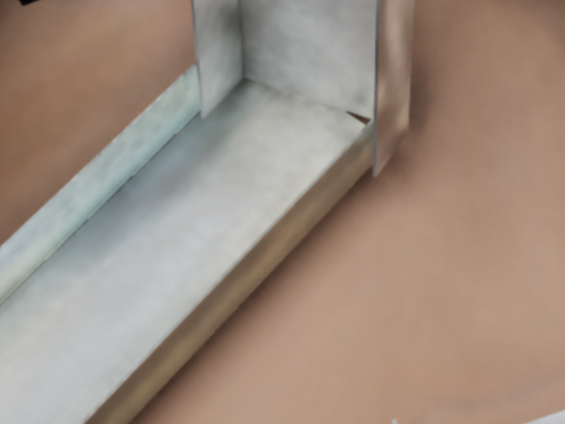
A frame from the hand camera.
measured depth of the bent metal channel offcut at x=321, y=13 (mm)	225
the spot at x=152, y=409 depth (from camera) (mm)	219
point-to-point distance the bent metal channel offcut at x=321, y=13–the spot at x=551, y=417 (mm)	78
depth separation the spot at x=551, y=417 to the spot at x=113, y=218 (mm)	33
